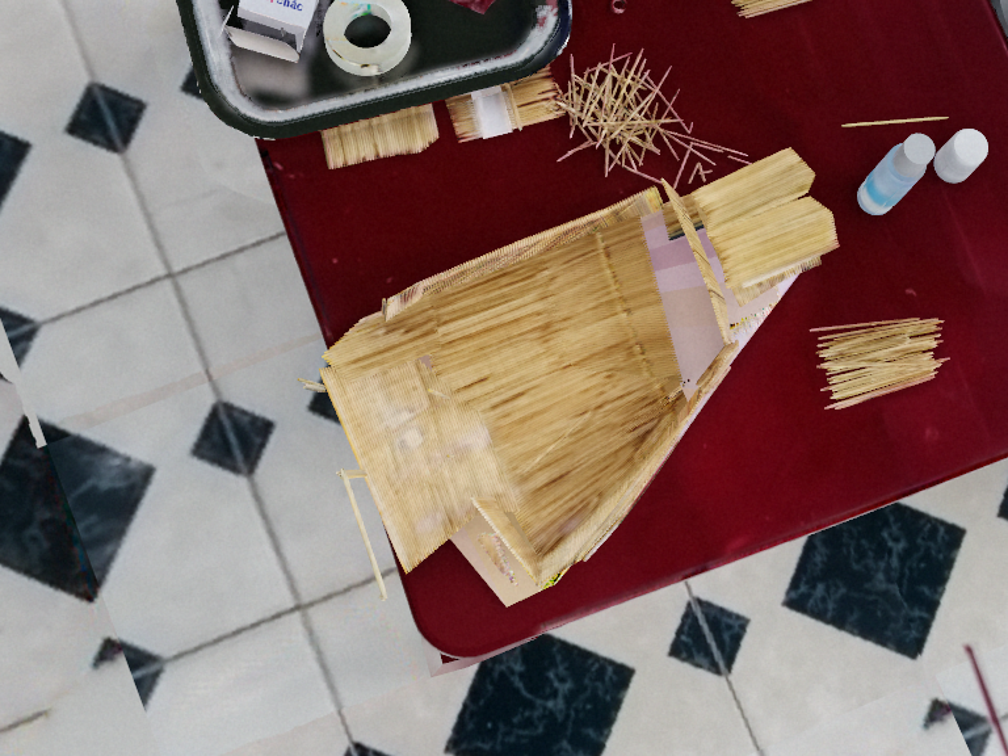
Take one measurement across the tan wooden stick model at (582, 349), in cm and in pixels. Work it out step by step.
Real size ≈ 15.3 cm
Endpoints: (534, 234), (643, 493)
Size in pixels = √((643 − 534)² + (493 − 234)²) = 281 px
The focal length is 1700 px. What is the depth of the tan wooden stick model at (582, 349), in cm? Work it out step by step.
Depth = focal length × real size ÷ size in pixels = 1700 × 15.3 ÷ 281 = 92.6 cm
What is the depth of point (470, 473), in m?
0.906
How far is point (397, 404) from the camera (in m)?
0.912
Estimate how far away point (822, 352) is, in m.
0.943
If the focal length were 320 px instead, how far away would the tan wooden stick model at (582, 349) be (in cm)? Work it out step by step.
Depth = focal length × real size ÷ size in pixels = 320 × 15.3 ÷ 281 = 17.4 cm
